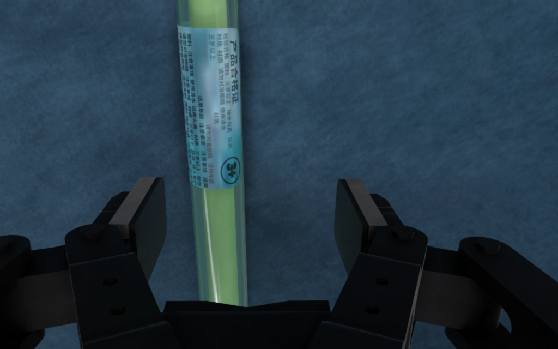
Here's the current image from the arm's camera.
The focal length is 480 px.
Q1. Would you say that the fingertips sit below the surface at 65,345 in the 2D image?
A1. no

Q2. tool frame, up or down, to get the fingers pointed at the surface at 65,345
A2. down

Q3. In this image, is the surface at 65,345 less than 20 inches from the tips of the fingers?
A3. yes

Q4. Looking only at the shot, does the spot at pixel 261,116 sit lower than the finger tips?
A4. no

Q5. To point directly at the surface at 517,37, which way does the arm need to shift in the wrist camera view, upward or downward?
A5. up

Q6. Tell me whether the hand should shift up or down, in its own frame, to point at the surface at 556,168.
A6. down

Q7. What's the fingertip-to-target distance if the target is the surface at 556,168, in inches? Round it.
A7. 8

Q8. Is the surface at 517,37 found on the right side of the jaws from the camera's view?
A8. yes

